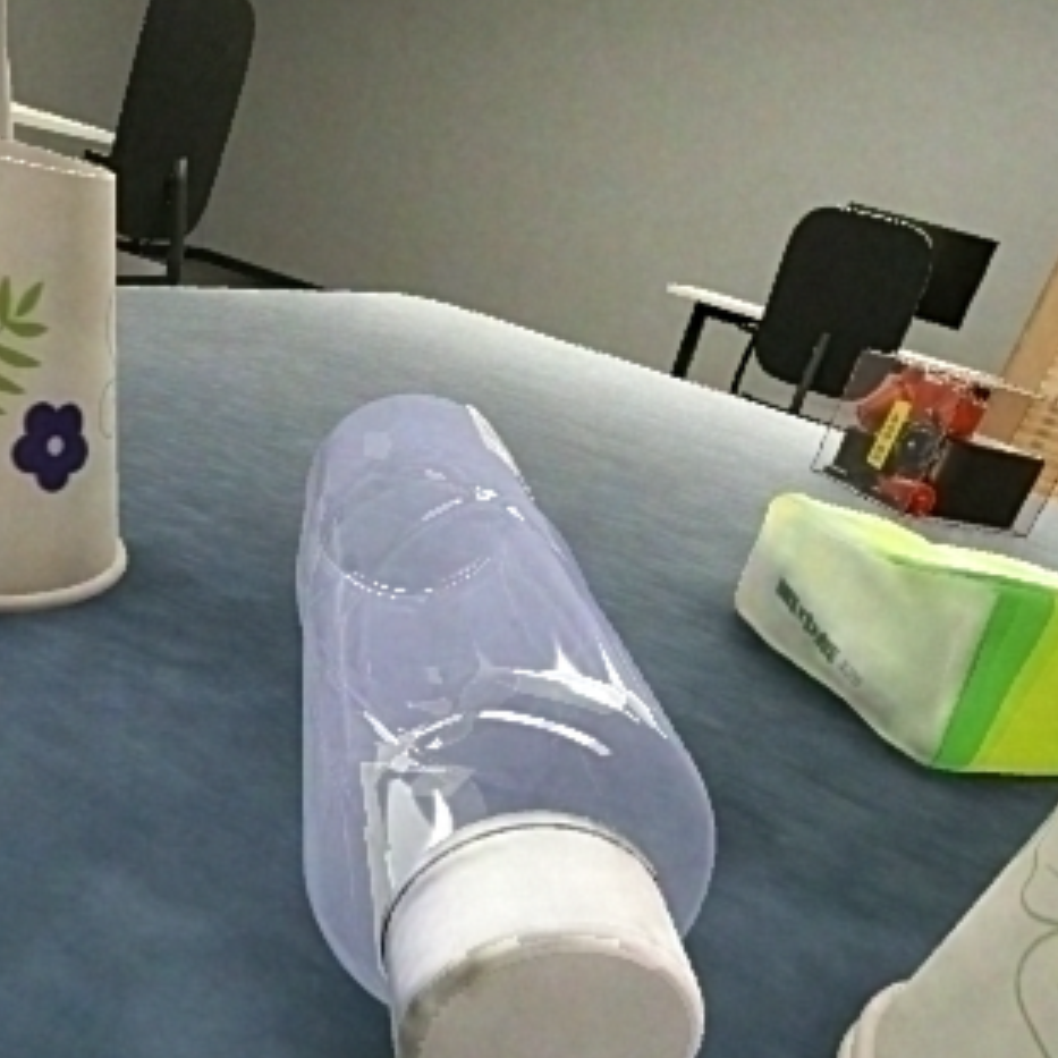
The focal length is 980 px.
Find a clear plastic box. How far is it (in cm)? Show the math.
Location: (893, 450)
Opposite edges: (837, 410), (1054, 483)
Apparent size = √((1054 - 837)² + (483 - 410)²) = 229 px
Actual size ≈ 13.6 cm
Distance = focal length × actual size / apparent size = 980 × 13.6 / 229 = 58.2 cm
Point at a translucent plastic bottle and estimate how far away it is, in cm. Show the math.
Location: (474, 600)
Opposite edges: (303, 717), (625, 647)
Apparent size = √((625 - 303)² + (717 - 647)²) = 330 px
Actual size ≈ 4.5 cm
Distance = focal length × actual size / apparent size = 980 × 4.5 / 330 = 13.4 cm
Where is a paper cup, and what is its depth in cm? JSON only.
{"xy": [11, 474], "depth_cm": 19.4}
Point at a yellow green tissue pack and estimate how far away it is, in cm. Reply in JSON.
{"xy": [984, 620], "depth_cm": 24.0}
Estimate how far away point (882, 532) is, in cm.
28.5
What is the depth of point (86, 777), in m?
0.16
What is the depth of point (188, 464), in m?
0.32
